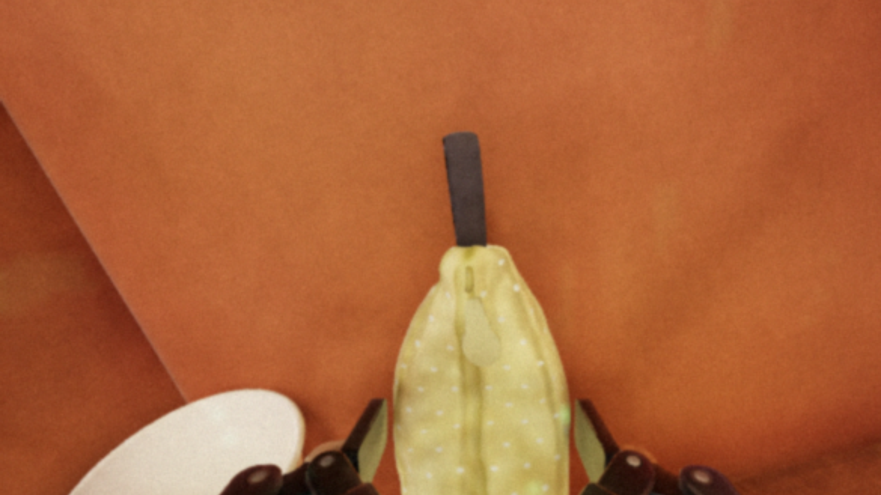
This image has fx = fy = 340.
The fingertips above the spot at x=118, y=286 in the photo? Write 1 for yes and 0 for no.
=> 0
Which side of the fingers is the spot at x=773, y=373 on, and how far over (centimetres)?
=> 15.8 right
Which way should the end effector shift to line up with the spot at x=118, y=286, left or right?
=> left
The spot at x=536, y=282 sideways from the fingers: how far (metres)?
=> 0.028 right
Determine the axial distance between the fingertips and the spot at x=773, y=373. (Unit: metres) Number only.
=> 0.015
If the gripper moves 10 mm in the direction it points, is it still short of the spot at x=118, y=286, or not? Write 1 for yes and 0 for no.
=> 1
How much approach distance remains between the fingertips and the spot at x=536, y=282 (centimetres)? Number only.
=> 0.5
